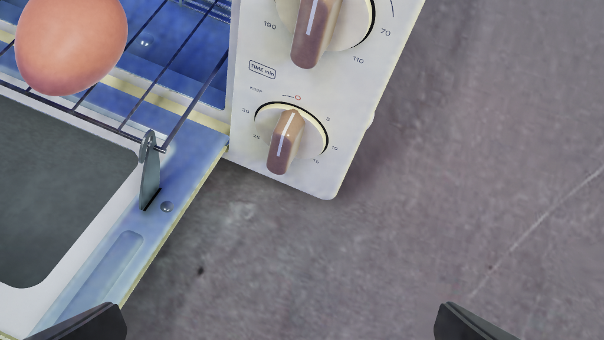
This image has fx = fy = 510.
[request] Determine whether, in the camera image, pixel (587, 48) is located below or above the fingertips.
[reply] In the camera image, pixel (587, 48) is above the fingertips.
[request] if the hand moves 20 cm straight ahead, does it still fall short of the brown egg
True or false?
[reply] False.
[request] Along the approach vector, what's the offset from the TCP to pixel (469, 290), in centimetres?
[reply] 11.4 cm in the pointing direction.
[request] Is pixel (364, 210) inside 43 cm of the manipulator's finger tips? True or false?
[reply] True.
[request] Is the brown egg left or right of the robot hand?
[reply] left
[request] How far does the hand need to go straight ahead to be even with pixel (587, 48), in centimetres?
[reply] Something like 33.3 cm.
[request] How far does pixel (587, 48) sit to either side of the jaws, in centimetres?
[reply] Looks like 25.1 cm right.
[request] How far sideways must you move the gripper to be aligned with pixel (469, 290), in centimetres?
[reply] It's 10.4 cm right.
